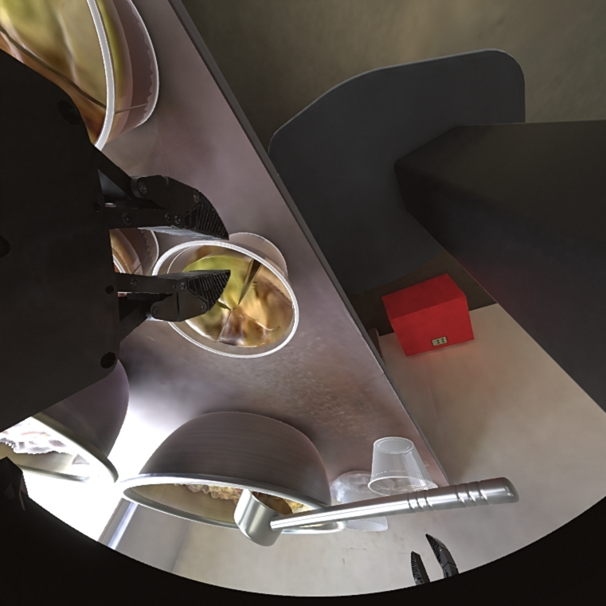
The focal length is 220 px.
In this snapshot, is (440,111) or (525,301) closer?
(525,301)

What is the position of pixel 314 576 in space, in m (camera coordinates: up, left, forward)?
(-0.918, -0.037, 0.756)

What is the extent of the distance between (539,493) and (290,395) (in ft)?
2.675

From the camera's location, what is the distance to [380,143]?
1.873ft

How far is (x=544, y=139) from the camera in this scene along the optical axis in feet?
0.927

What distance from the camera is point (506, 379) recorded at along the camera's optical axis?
0.887 metres

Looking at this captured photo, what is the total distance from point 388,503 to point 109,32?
521 mm

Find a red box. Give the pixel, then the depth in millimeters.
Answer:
(417, 310), 981 millimeters

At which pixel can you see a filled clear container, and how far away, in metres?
[101,142], 0.144 metres

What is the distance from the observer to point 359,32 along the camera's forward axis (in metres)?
0.634

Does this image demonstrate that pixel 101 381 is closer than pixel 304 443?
Yes

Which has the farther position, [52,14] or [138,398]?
[138,398]

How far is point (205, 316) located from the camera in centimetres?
24.5

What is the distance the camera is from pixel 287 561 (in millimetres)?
816

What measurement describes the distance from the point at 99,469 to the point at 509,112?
1.060m

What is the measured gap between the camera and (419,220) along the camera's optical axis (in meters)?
0.558

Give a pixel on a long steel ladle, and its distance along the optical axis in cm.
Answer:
[257,513], 47.3 cm

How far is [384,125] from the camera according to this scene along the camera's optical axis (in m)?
0.548

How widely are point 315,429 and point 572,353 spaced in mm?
497

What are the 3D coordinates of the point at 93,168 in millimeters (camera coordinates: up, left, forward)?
(39, 60, 64)

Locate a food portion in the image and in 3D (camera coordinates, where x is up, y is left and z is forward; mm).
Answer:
(245, 333), at (-33, 63, 245)
